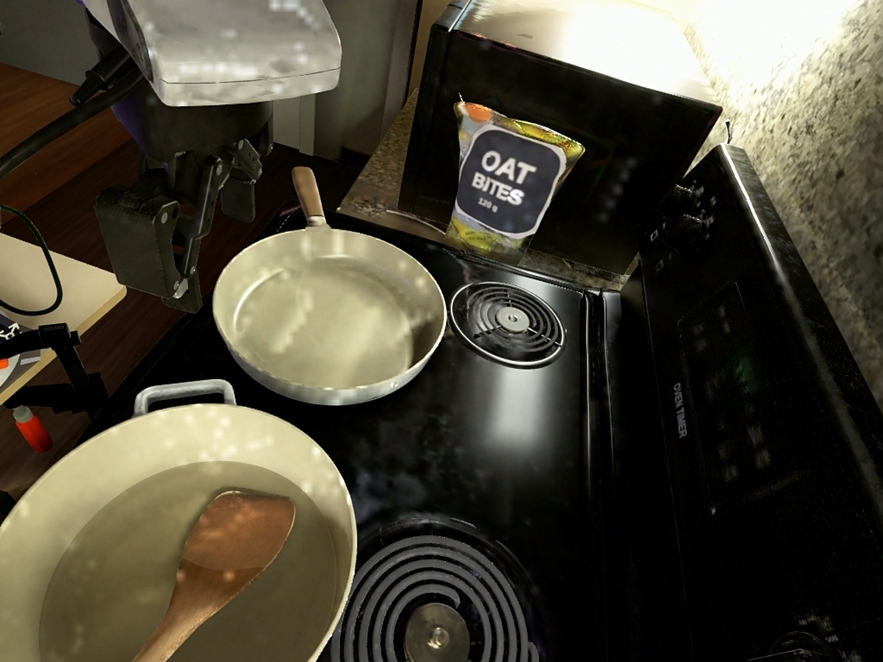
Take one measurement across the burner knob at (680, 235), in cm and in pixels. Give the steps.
True span ≈ 4.3 cm
Opposite edges: (671, 246), (697, 219)
Apparent span = √((697 - 671)² + (246 - 219)²) = 37 px
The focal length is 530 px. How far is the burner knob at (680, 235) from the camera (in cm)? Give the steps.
Distance from the camera = focal length × true span / apparent span = 530 × 4.3 / 37 = 61.6 cm
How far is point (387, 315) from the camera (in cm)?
73.6
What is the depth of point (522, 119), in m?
0.86
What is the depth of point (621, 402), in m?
0.71
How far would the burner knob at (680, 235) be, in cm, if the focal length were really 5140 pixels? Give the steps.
Distance from the camera = focal length × true span / apparent span = 5140 × 4.3 / 37 = 597.4 cm
